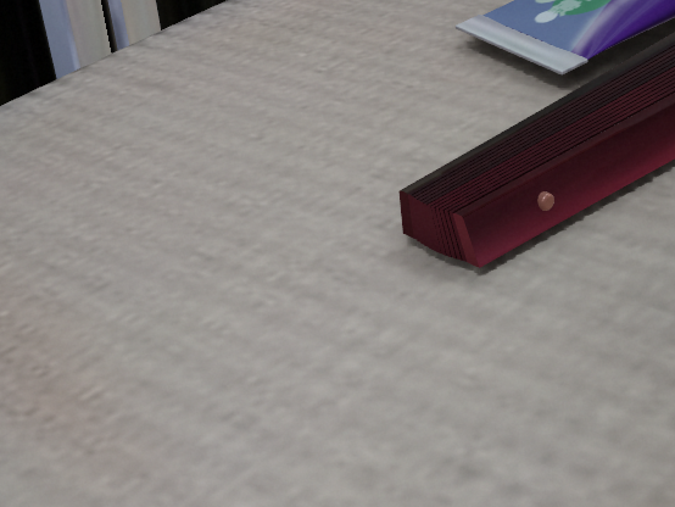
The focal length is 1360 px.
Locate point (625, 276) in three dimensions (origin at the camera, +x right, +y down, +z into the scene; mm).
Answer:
(65, 5, 305)

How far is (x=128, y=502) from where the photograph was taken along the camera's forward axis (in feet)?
0.840

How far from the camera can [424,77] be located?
1.349 ft

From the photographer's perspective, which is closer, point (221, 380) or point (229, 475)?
point (229, 475)

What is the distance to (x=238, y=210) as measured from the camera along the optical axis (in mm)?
351

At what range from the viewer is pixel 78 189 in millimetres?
371

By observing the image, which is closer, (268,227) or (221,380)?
(221,380)

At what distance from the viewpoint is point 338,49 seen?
43.8cm

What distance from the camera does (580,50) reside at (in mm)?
395

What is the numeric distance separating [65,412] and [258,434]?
43 mm

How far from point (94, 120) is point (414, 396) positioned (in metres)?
0.176

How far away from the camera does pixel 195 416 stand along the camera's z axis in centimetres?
27.7

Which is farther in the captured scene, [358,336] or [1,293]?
[1,293]

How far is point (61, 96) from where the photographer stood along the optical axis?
42.8 cm

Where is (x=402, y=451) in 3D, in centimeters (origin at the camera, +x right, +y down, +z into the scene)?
(1.2, 3.8, 26.0)

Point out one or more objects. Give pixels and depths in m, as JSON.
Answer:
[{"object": "purple toothpaste tube", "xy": [570, 14], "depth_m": 0.409}]

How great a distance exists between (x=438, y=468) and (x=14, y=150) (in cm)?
19.5

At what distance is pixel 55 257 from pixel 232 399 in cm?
8.2
